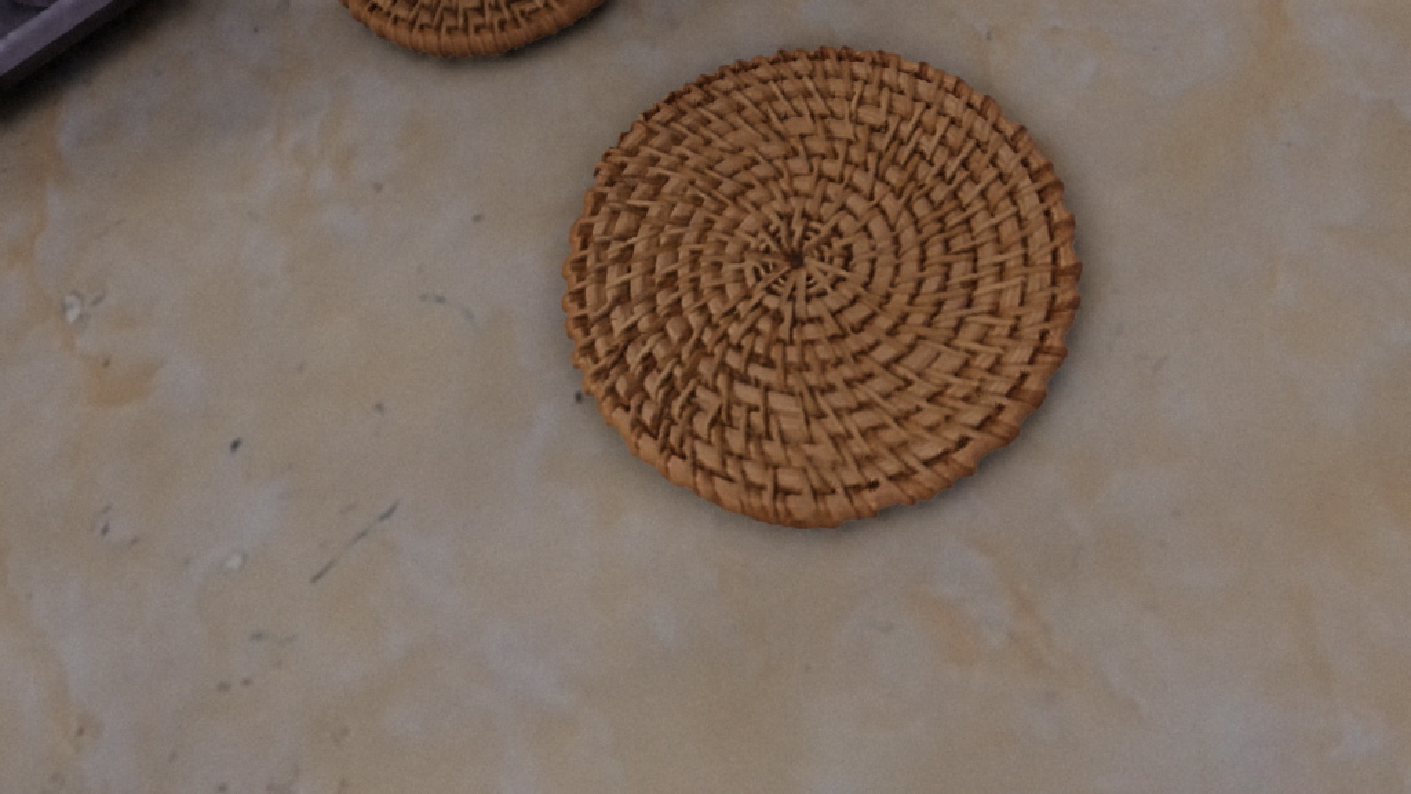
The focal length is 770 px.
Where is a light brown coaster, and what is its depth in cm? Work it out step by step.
Location: (832, 204)
Endpoints: (587, 188), (1049, 378)
Size in pixels = sqrt((1049 - 587)^2 + (378 - 188)^2) = 500 px
Actual size: about 10.5 cm
Distance = focal length * actual size / size in pixels = 770 * 10.5 / 500 = 16.2 cm
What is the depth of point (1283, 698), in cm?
13.3
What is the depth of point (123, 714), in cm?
16.3
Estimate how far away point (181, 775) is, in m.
0.158
